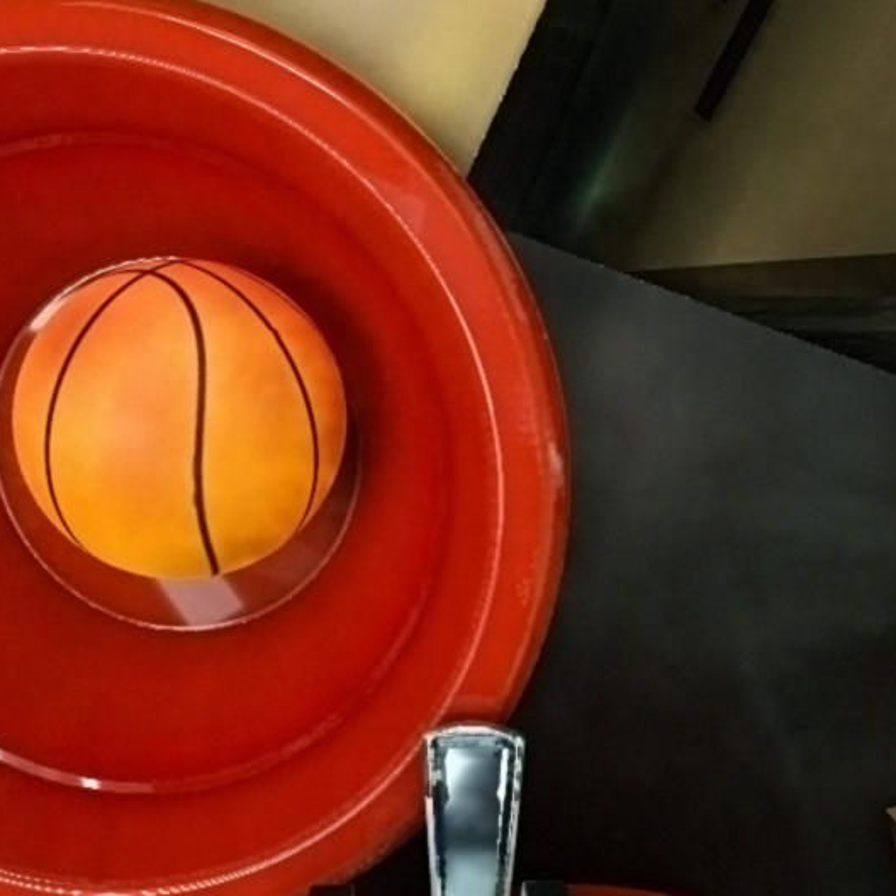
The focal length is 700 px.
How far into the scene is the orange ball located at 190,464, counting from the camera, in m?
0.111 metres
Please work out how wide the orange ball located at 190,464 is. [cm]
5.7 centimetres
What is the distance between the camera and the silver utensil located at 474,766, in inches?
4.7 inches
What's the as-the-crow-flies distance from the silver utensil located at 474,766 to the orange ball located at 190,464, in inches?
2.7 inches
